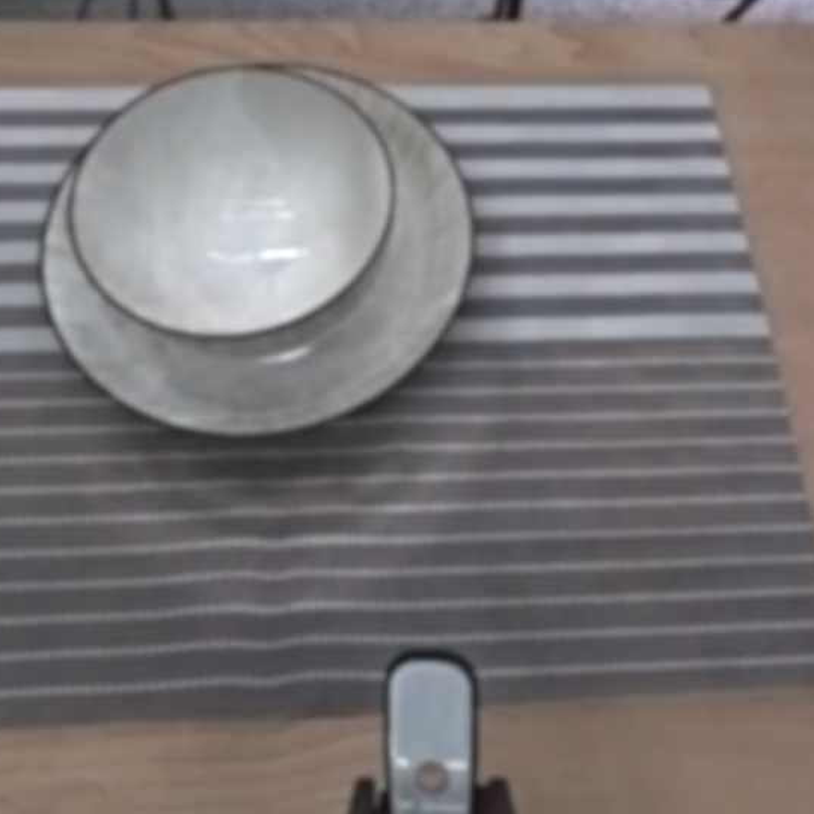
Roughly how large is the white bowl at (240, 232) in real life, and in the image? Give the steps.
Real span ≈ 11.6 cm
Edges: (67, 213), (396, 213)
Span in the image = 396 - 67 = 329 px
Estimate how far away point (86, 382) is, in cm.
26.9
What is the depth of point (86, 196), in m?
0.221
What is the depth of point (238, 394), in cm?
26.0
